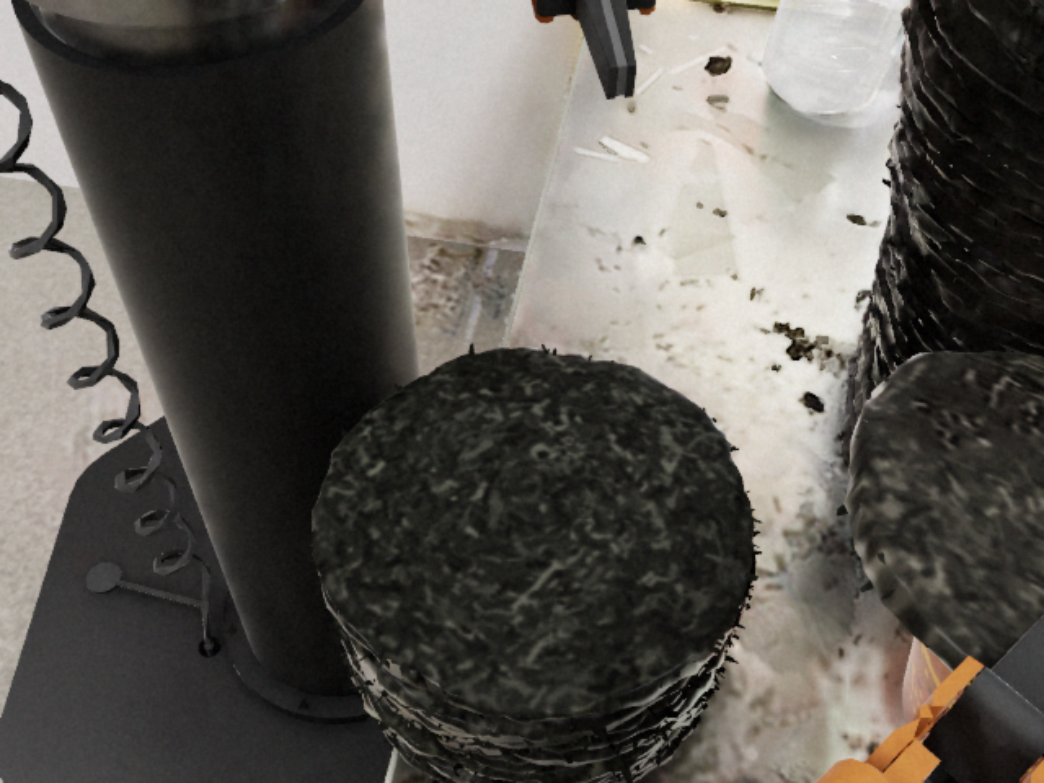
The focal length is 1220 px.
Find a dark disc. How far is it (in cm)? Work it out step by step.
Pixel: (527, 579)
Edges: (321, 486), (746, 586)
Size in the image = √((746 − 321)² + (586 − 486)²) = 437 px
Actual size ≈ 20.7 cm
Depth = focal length × actual size ÷ size in the image = 1220 × 20.7 ÷ 437 = 57.8 cm
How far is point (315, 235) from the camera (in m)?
0.566
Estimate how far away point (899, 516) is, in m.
0.383
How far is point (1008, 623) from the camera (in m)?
0.355
